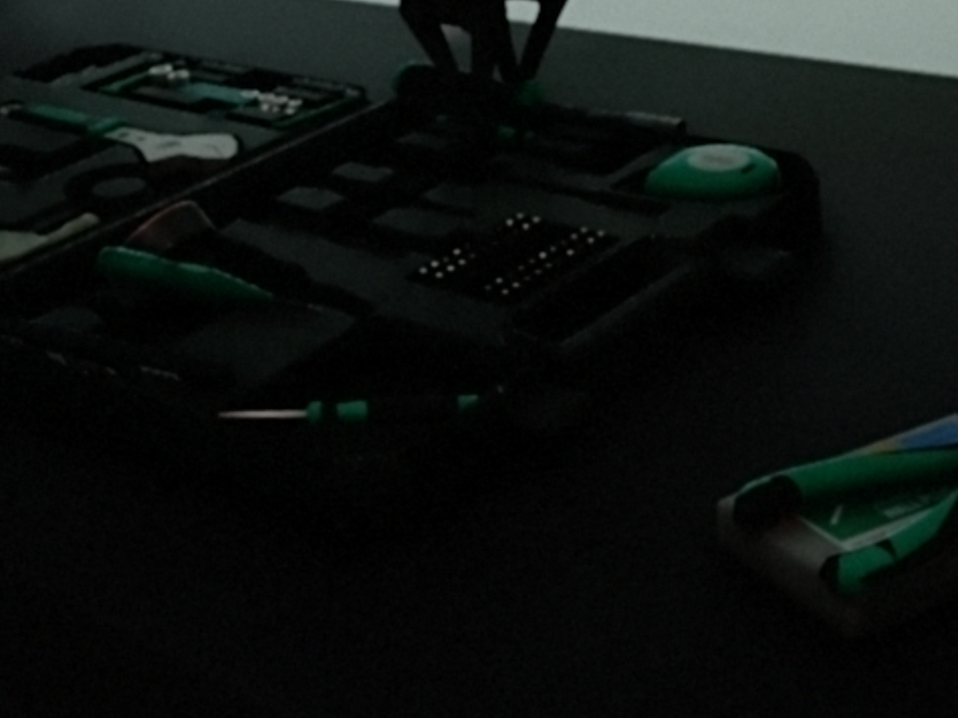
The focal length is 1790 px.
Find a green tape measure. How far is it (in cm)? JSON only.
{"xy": [696, 178], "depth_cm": 86.6}
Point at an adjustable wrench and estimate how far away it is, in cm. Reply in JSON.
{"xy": [109, 136], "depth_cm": 104.2}
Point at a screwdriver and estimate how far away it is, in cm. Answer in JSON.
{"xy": [408, 408], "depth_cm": 70.6}
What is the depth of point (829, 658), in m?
0.579
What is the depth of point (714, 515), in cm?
66.3
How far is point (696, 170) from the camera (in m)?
0.872
